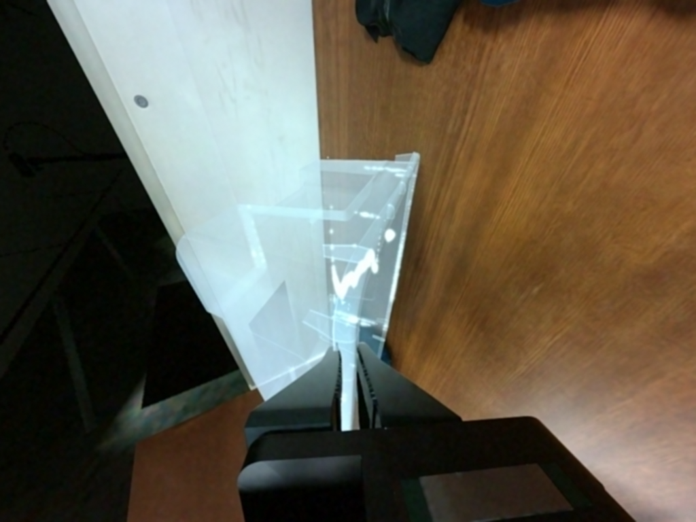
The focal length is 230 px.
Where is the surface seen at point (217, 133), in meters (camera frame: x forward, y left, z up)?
(0.471, 0.271, 0.264)

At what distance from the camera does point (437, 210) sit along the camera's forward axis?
0.32m

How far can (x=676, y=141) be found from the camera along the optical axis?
0.468 ft

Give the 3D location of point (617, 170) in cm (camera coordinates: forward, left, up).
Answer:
(16.7, -19.8, 6.7)

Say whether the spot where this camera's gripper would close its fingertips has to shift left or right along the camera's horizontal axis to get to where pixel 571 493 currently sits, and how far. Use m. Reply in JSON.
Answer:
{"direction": "right", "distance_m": 0.038}

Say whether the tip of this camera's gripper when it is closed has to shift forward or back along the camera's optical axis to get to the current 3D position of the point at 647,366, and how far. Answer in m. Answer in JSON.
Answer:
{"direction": "forward", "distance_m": 0.052}

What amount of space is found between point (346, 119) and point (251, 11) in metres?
0.24

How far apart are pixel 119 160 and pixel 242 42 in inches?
13.26

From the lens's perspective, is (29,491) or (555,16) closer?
(555,16)

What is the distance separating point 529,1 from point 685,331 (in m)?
0.28

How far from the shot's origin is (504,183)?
23.5 cm

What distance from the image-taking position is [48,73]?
365 mm

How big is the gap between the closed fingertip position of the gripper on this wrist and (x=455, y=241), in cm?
24.3

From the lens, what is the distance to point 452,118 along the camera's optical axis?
0.862 feet

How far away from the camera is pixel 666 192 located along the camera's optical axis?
0.15 m

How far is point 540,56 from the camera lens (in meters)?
0.18

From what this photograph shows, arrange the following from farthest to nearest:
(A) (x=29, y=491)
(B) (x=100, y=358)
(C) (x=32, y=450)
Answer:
1. (A) (x=29, y=491)
2. (C) (x=32, y=450)
3. (B) (x=100, y=358)

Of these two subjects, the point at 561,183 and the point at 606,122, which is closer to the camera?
the point at 606,122

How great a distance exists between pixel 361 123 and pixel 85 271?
0.70 meters

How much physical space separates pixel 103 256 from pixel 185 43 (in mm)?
484

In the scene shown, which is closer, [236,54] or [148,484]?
[236,54]

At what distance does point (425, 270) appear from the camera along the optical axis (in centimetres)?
37.4

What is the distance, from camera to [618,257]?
0.588 feet

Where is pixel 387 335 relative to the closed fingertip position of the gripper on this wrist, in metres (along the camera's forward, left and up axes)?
(0.431, -0.096, -0.131)

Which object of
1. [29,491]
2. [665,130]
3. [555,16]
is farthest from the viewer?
[29,491]

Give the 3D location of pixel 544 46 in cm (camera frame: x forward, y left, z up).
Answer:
(18.1, -15.7, 17.1)

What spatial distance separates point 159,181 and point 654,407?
2.470 feet
